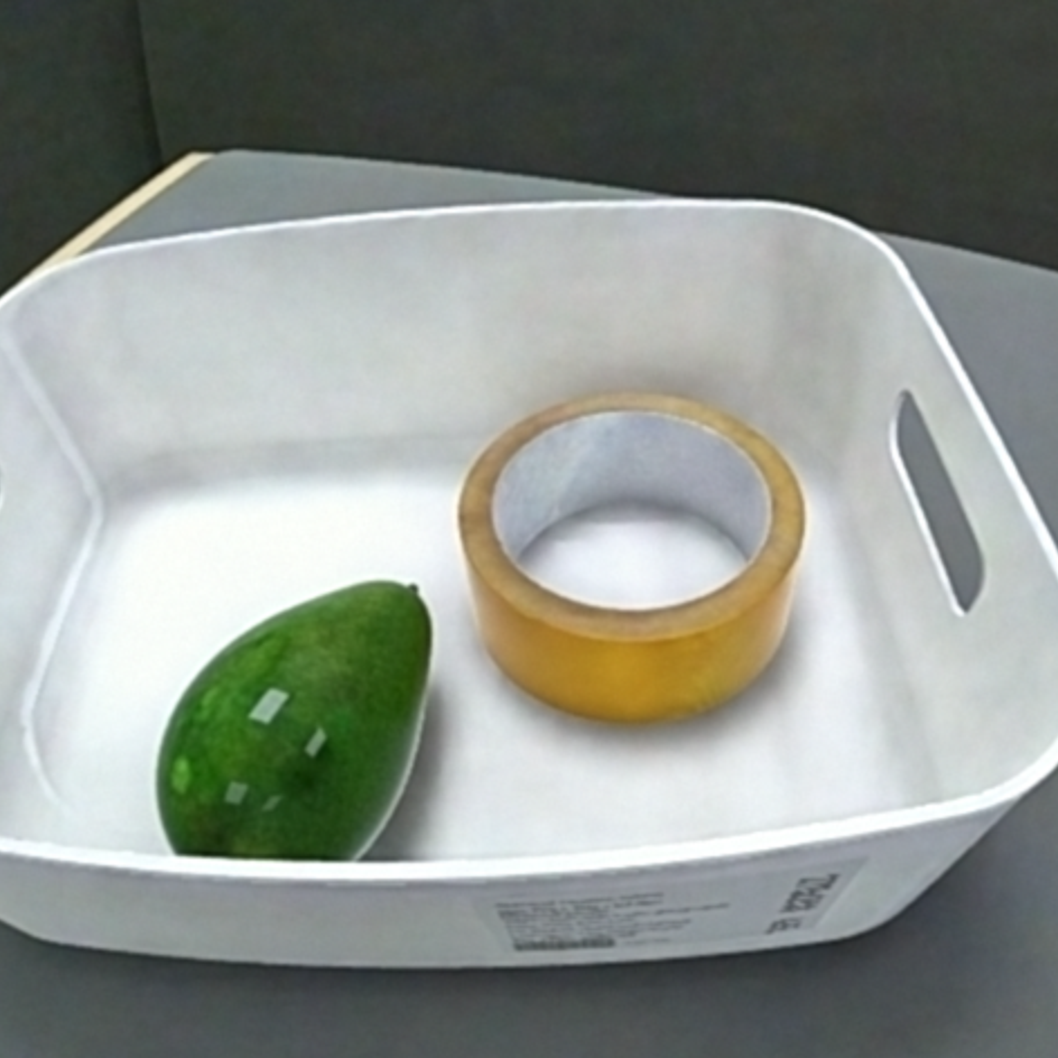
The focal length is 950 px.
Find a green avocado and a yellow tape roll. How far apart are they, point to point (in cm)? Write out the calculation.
Green avocado: at (281, 769), depth: about 18.1 cm
Yellow tape roll: at (525, 646), depth: about 23.8 cm
Gap in the image plane: about 4.9 cm
Depth gap = 23.8 - 18.1 = 5.7 cm
Distance = sqrt(gap in the image plane^2 + depth gap^2) = sqrt(4.9^2 + 5.7^2) = 7.5 cm
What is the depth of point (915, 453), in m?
0.337
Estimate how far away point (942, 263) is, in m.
0.440
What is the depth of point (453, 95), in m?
0.691
